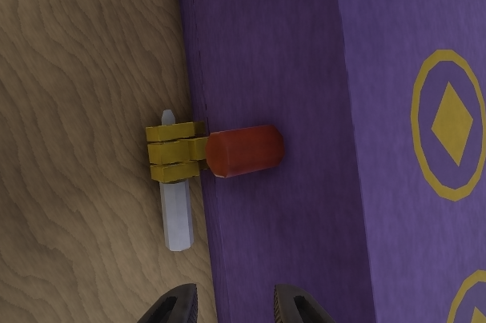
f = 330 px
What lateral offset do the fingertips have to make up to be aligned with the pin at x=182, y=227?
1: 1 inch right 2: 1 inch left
2
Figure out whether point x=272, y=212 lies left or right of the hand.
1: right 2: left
1
